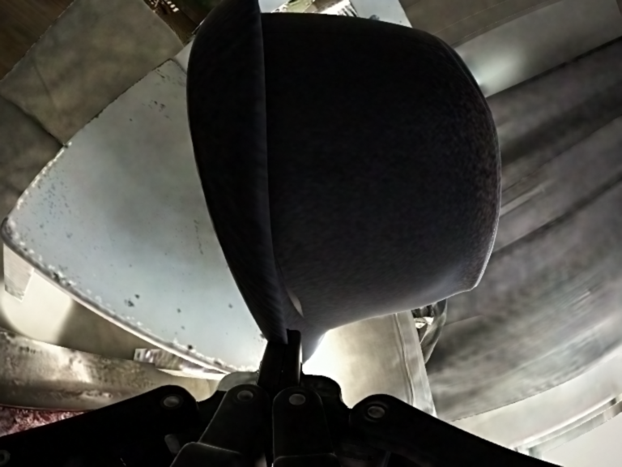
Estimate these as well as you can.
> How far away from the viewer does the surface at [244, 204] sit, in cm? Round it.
Roughly 7 cm.
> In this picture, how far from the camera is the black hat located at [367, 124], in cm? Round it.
It's 8 cm away.
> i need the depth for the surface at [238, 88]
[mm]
Its depth is about 61 mm.
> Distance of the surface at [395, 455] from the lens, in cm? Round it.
The depth is 6 cm.
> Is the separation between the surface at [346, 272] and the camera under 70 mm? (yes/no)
No
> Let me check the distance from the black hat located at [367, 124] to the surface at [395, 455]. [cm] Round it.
Straight line: 9 cm.
